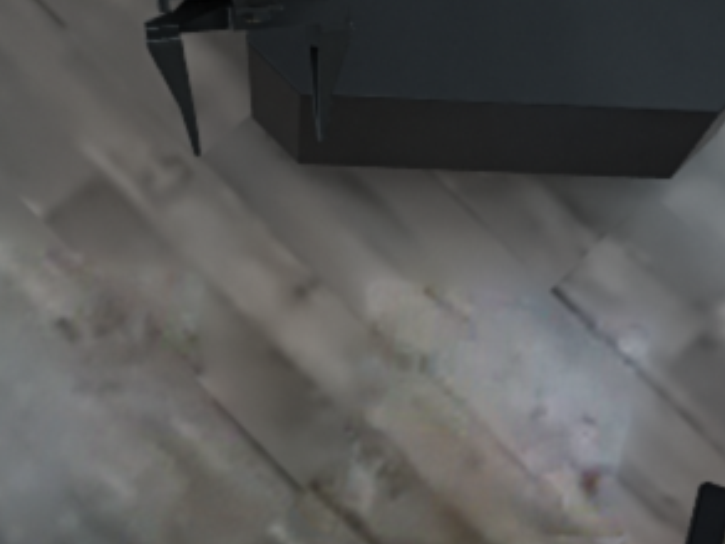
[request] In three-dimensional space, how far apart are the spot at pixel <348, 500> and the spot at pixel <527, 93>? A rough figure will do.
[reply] Approximately 2 feet
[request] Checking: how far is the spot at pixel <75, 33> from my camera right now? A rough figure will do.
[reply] Approximately 6 feet
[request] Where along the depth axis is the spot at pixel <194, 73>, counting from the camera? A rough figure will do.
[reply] Approximately 6 feet
